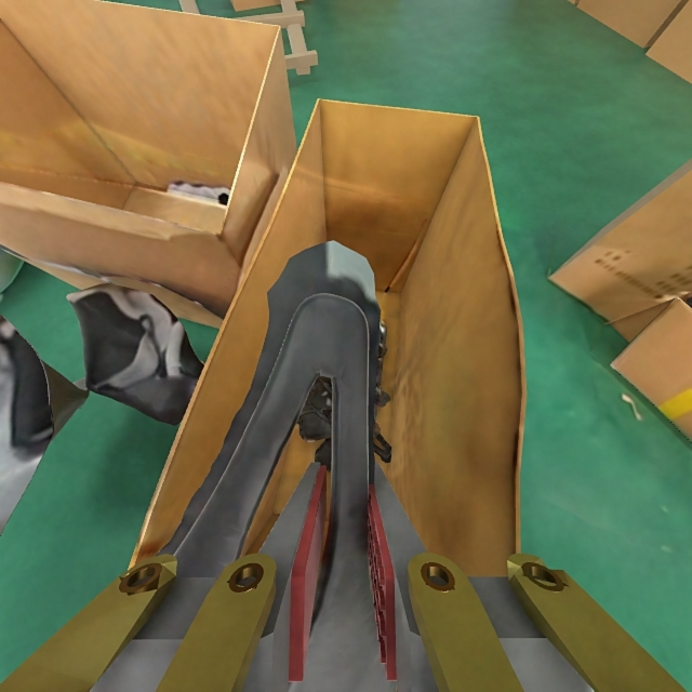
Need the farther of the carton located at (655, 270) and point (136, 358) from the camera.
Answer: The carton located at (655, 270).
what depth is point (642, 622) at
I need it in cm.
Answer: 56.6 cm.
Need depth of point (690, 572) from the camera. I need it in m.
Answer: 0.599 m.
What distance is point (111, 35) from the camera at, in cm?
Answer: 60.4 cm.
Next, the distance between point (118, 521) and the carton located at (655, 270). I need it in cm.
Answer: 173.6 cm.
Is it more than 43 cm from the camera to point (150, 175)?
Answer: Yep.
